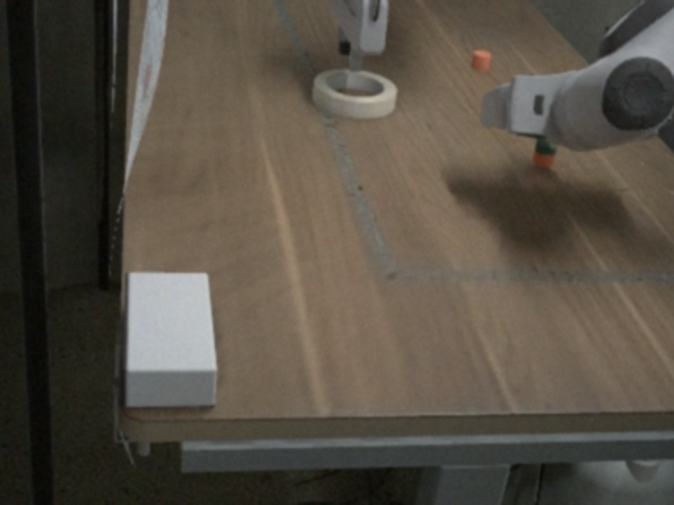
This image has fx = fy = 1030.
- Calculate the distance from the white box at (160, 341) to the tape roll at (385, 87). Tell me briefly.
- Best guess: 0.68 meters.
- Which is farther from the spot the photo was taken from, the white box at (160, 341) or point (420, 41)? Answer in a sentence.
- Point (420, 41) is farther.
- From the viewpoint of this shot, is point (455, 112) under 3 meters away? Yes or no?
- yes
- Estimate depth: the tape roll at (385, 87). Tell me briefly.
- Approximately 1.41 meters.
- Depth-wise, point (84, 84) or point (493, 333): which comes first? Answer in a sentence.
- That's point (493, 333).
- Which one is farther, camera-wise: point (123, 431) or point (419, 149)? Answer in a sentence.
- Point (419, 149) is the more distant one.
